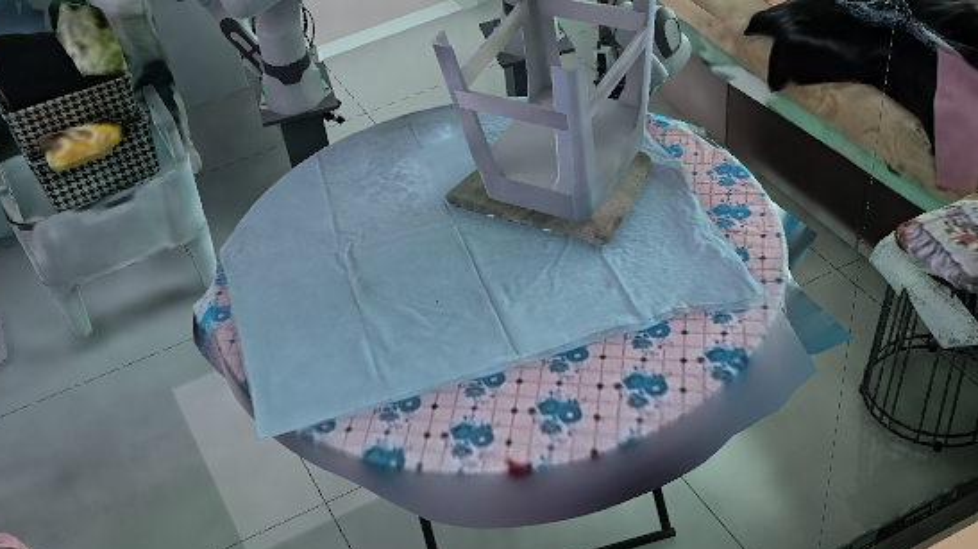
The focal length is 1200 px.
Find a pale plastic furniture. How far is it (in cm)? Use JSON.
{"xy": [63, 245], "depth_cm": 338.6}
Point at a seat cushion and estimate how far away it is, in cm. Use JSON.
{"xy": [476, 199], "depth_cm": 262.4}
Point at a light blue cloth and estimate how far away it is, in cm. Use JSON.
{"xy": [394, 263], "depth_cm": 254.8}
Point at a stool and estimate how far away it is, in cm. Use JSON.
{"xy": [569, 129], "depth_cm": 229.6}
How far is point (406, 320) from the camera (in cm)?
241.5
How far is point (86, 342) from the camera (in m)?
3.621
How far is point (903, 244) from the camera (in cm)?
273.4
